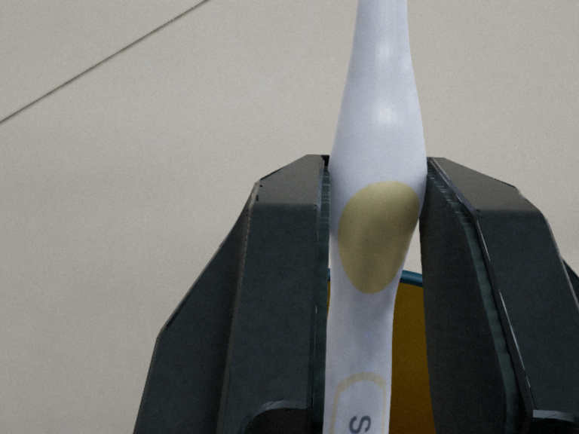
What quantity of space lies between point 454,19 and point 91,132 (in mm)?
162

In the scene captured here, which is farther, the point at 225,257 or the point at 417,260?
the point at 417,260

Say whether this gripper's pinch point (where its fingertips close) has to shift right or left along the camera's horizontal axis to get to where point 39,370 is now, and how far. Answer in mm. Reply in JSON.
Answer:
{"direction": "left", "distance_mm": 89}

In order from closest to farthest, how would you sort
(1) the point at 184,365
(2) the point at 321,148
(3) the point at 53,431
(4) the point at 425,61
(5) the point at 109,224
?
(1) the point at 184,365 → (3) the point at 53,431 → (5) the point at 109,224 → (2) the point at 321,148 → (4) the point at 425,61

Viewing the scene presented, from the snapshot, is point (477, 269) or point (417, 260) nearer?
point (477, 269)

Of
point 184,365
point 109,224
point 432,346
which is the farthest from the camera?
point 109,224

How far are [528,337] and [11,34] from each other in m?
0.285

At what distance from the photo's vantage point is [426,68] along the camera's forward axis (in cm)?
30.2

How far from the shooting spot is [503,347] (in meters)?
0.062

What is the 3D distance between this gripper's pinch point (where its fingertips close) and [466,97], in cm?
20.1

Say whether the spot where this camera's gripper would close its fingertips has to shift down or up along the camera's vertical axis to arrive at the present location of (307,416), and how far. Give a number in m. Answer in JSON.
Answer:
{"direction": "down", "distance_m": 0.022}

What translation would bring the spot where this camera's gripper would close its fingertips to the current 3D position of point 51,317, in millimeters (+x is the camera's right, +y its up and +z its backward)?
(-88, -39, -126)

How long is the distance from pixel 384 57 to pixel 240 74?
0.680 feet

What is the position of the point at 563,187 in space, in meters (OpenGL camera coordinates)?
(0.101, 0.011, -0.273)

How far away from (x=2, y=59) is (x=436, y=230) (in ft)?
0.818

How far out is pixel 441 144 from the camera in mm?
281

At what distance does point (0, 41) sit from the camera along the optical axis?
295 millimetres

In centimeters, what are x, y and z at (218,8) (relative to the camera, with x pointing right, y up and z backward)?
(-3.1, 9.0, -31.3)

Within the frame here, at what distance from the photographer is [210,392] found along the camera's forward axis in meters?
0.065

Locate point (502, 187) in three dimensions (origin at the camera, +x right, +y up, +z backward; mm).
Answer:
(25, 3, -86)

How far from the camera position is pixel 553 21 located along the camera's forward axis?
321 mm

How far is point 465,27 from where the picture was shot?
0.316 metres

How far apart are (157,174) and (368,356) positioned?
16.9 cm

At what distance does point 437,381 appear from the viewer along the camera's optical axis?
0.284 feet

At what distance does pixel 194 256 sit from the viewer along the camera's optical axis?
0.248m

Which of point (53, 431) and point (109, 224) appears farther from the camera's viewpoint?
point (109, 224)

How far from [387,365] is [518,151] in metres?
0.188
